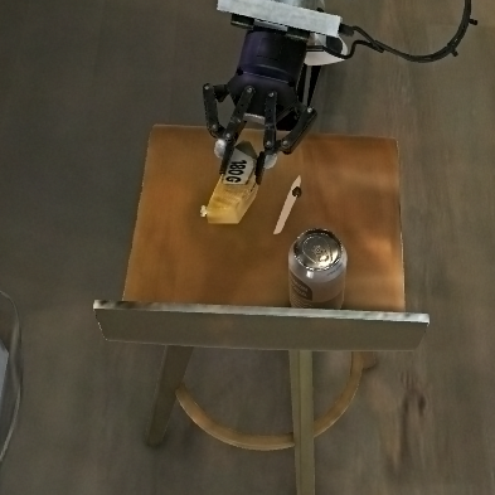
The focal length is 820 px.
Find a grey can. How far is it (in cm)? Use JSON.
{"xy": [311, 265], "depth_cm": 90.1}
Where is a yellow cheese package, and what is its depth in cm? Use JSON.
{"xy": [229, 190], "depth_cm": 91.4}
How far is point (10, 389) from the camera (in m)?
1.512
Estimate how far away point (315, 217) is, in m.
1.079
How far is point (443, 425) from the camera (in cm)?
155.1
